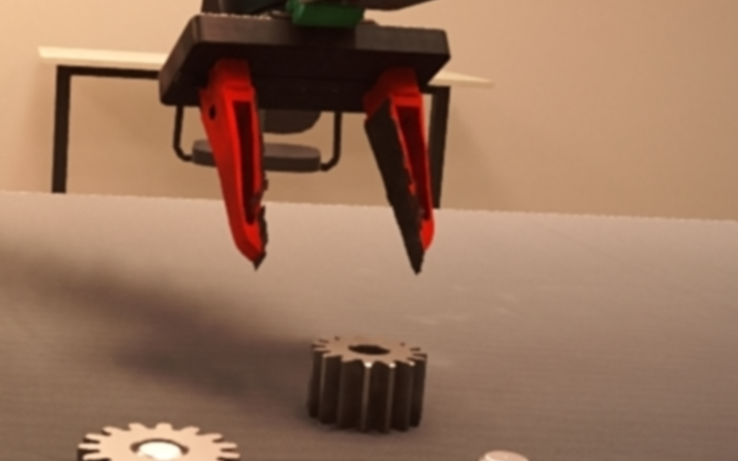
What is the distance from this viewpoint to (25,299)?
25.36 inches

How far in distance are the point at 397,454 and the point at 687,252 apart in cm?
51.2

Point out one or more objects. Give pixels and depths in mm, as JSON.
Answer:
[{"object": "silver planetary gear", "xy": [344, 391], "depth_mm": 488}]

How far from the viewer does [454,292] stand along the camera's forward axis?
0.745m

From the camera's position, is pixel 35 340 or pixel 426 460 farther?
pixel 35 340

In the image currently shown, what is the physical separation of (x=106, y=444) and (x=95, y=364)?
0.199m

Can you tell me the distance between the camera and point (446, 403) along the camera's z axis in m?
0.537

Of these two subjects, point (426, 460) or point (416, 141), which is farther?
point (416, 141)

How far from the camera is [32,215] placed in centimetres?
87.6

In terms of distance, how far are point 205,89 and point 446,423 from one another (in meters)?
0.158

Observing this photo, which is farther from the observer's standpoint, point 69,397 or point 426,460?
point 69,397

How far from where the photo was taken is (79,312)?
62.8 cm

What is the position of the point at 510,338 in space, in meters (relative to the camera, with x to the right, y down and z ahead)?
(0.066, 0.051, 0.652)

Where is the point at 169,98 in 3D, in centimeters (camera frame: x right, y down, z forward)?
(-8.0, -5.3, 54.5)

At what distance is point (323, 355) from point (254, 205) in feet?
0.208

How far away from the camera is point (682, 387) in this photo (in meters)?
0.592

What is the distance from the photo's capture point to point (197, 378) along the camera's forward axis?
1.767 feet

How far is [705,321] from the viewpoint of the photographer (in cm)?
72.6
